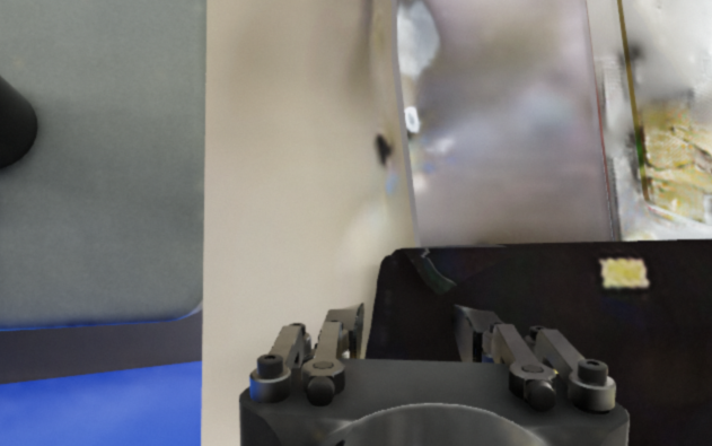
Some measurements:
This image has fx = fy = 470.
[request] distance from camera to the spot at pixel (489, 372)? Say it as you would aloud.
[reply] one hundred thirty-one millimetres
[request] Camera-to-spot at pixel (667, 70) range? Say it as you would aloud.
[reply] three hundred one millimetres
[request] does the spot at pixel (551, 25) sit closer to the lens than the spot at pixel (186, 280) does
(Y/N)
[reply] Y
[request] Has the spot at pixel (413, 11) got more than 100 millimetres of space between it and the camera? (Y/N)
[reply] Y
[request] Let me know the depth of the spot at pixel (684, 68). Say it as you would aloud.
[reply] three hundred four millimetres
